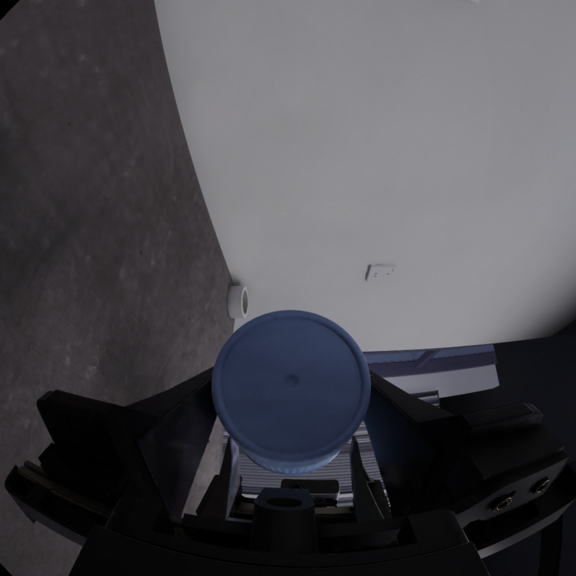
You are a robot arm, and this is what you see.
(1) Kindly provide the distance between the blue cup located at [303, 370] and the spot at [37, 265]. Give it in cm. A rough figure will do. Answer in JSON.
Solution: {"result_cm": 27}
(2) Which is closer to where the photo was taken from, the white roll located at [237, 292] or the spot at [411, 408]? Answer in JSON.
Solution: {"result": "spot at [411, 408]"}
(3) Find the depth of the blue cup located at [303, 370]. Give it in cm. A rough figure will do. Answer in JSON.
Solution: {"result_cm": 9}
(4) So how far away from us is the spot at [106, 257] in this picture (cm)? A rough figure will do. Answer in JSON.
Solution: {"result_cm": 31}
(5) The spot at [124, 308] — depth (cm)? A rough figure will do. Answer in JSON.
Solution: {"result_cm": 35}
